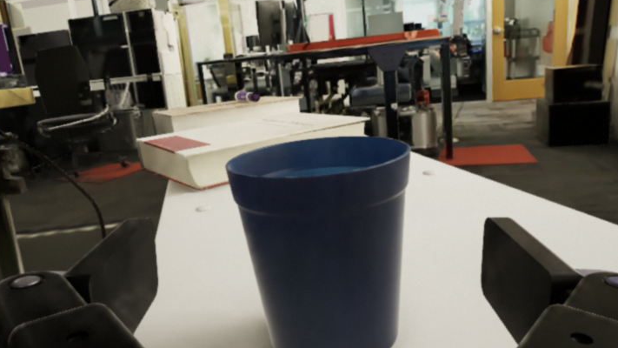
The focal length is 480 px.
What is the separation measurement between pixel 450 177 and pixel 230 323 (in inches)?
11.42

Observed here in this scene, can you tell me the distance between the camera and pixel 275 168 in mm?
227

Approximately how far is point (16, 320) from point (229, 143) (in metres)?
0.453

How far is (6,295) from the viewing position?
0.249 feet

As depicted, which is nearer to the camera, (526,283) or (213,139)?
(526,283)

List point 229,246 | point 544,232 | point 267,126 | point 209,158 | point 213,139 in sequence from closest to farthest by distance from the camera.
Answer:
point 544,232
point 229,246
point 209,158
point 213,139
point 267,126

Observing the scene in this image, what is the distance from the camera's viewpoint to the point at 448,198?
395 mm

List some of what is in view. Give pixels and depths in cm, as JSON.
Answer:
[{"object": "blue cup", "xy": [353, 229], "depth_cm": 16.9}]

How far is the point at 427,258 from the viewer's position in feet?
0.936

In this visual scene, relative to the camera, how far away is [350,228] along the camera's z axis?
169mm

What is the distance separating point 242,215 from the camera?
0.615ft

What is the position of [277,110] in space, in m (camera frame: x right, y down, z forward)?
(-0.057, -0.117, 0.876)

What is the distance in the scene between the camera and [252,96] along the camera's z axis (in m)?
0.887

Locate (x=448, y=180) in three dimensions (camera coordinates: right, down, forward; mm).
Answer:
(130, 6, 449)

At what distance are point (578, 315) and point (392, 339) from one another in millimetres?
144

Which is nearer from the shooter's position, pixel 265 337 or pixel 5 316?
pixel 5 316

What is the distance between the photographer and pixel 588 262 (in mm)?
260

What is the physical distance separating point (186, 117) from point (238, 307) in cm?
60.1
